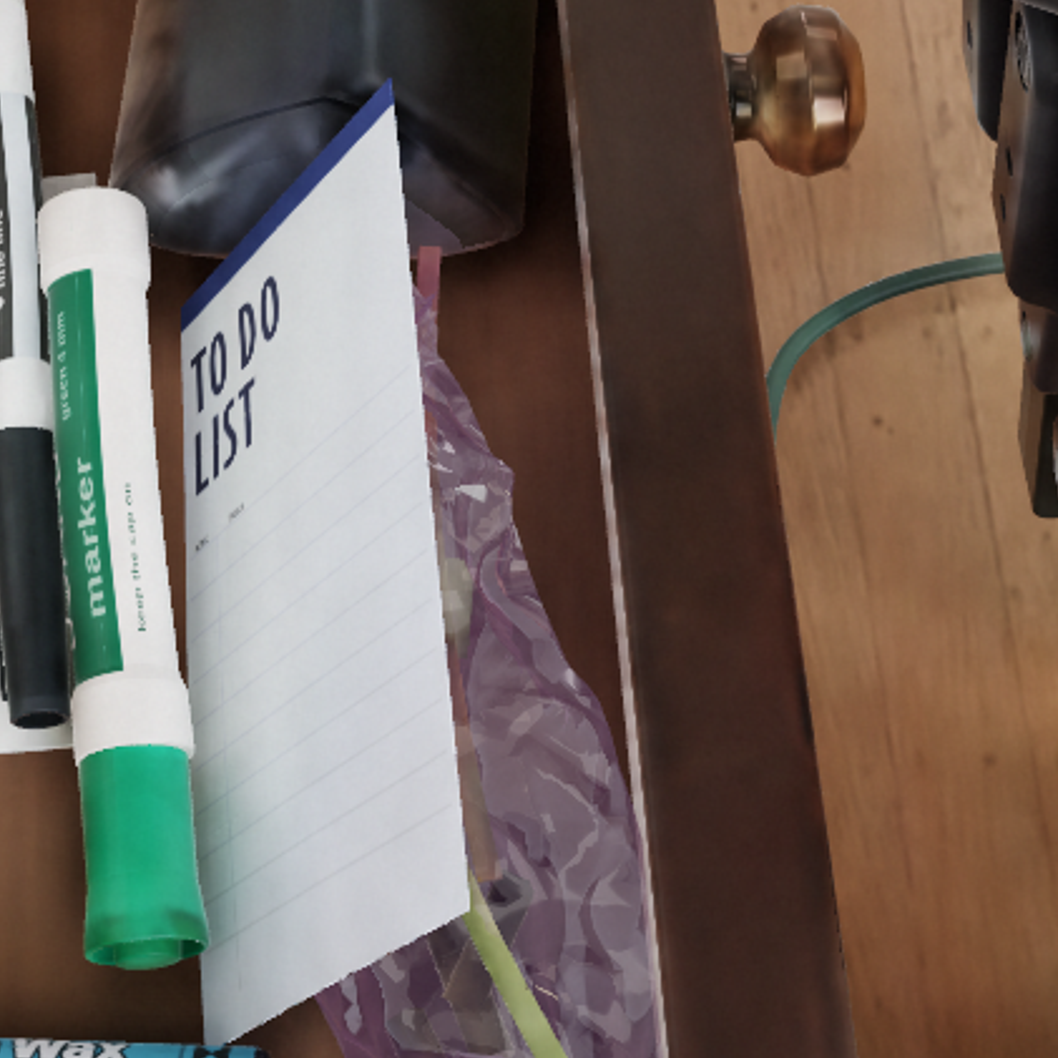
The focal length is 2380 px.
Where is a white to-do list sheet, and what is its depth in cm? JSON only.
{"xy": [285, 375], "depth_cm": 35.9}
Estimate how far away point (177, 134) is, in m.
0.37
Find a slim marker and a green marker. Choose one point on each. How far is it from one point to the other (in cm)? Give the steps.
Slim marker: pixel (13, 204), depth ≈ 38.6 cm
Green marker: pixel (109, 491), depth ≈ 35.9 cm
Offset in the image plane ≈ 5.0 cm
Depth offset = 38.6 − 35.9 = 2.7 cm
Straight-line distance = √(offset in the image plane² + depth offset²) = √(5.0² + 2.7²) = 5.7 cm
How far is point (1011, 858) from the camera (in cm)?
89.6
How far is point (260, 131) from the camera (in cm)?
36.7
